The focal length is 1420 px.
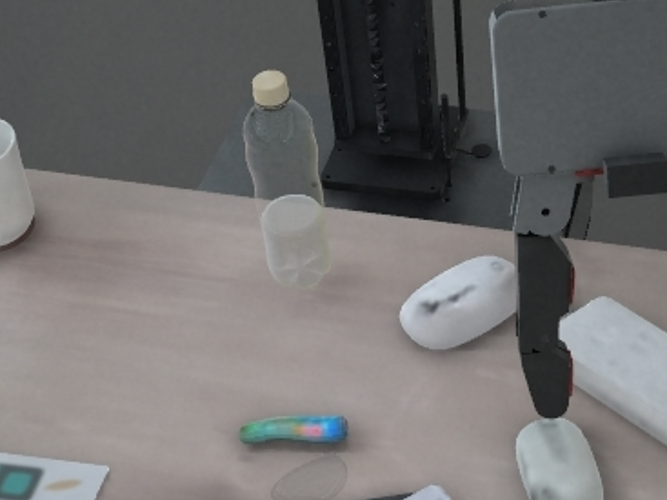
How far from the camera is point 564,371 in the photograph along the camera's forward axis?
1.034 m

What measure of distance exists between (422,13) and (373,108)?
201 mm

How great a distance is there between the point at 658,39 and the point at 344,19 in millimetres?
944

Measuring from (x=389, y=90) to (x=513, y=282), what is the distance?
2.264 feet

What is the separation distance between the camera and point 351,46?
188.6 cm

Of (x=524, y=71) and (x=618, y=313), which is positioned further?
(x=618, y=313)

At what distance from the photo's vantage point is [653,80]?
95.9cm

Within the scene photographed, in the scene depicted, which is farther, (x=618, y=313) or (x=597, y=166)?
(x=618, y=313)

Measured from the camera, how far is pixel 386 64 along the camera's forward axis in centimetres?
188.9

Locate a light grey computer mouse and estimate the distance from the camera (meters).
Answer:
[555,479], 1.105 meters

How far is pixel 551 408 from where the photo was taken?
104.4 centimetres

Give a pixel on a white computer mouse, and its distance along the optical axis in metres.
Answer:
[480, 293], 1.261 metres

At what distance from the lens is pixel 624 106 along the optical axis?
0.966 m

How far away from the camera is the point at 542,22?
37.43 inches

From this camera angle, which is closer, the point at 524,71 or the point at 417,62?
the point at 524,71

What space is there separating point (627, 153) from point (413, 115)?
96.9 centimetres

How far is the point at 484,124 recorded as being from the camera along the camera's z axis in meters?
2.037

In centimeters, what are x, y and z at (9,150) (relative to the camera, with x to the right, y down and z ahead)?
(-30.9, -9.5, 136.0)

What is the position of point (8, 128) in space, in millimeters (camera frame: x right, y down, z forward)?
(-317, -118, 1390)
